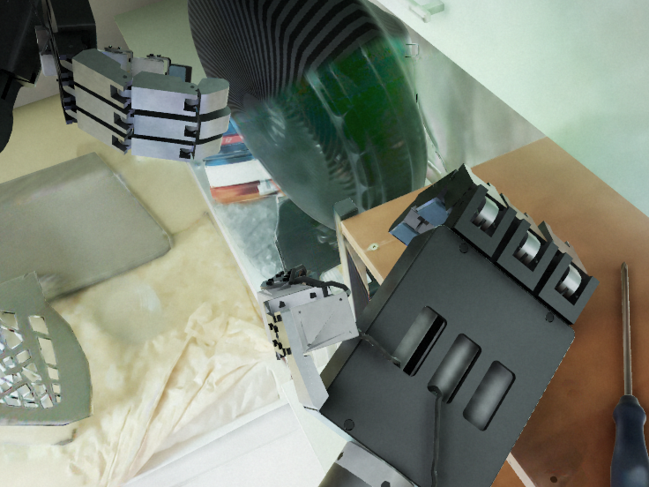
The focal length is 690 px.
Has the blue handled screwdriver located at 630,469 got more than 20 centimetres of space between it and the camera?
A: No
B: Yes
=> B
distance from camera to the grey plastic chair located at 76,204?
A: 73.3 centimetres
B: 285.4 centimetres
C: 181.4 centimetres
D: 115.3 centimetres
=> C
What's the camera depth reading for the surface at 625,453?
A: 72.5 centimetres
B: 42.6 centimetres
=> B
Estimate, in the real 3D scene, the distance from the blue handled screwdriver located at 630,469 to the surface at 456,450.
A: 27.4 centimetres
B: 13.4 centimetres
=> B
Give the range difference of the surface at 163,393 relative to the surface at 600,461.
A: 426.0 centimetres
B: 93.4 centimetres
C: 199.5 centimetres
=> B
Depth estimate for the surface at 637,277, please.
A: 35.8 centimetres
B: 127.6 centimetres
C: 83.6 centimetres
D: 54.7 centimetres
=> D
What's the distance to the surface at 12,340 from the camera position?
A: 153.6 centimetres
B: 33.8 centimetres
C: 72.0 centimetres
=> A
